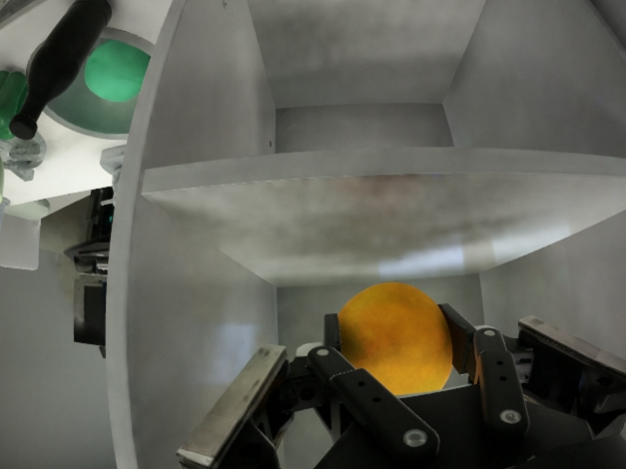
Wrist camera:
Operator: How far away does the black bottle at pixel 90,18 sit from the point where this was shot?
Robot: Around 13.7 cm.
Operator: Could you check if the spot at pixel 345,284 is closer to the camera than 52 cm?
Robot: Yes
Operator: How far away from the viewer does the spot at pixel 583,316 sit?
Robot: I'd estimate 16.9 cm.
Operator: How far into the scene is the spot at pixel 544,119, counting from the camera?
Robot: Around 20.2 cm.
